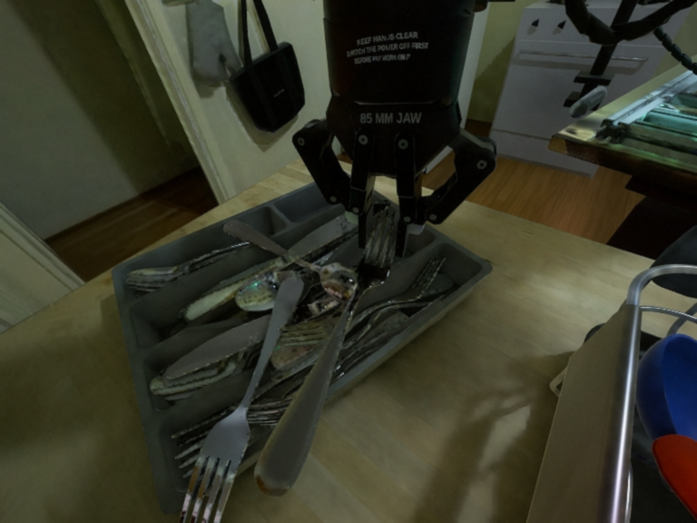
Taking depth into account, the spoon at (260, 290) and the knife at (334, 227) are 0.10 m apart.
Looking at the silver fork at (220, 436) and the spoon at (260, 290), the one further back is the spoon.
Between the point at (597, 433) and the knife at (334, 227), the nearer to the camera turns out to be the point at (597, 433).
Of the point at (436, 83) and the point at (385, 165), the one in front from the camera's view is the point at (436, 83).
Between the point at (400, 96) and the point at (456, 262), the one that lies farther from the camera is the point at (456, 262).
